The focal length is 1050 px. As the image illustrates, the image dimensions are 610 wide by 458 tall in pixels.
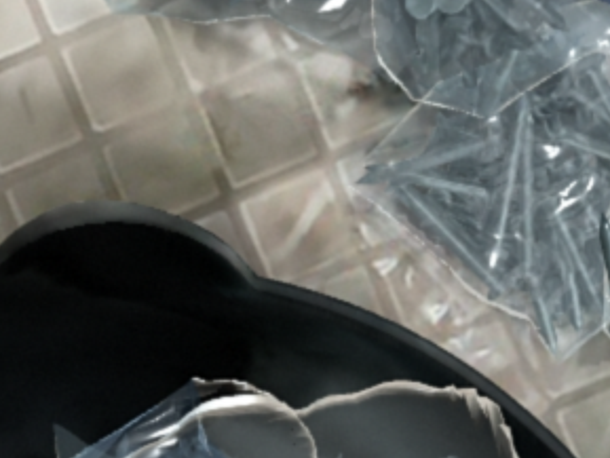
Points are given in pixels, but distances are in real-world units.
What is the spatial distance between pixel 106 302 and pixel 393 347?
0.053m

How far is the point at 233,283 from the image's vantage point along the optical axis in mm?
182

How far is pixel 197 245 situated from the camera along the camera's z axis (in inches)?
6.86

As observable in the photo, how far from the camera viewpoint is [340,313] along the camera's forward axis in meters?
0.174

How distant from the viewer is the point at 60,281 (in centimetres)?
18.2

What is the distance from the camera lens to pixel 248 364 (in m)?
0.225

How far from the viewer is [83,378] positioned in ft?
0.742

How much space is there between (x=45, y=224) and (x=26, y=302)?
21 mm

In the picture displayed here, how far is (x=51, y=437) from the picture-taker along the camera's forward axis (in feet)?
0.772

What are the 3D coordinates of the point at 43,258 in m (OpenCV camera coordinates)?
(-0.044, 0.005, 0.176)

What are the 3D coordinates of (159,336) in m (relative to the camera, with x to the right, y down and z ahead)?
(-0.030, 0.022, 0.216)

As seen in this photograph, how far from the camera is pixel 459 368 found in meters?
0.175

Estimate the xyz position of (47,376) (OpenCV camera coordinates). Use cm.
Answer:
(-5.4, 3.1, 22.2)

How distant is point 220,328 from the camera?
0.211m

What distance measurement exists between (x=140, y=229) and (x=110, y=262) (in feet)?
0.036
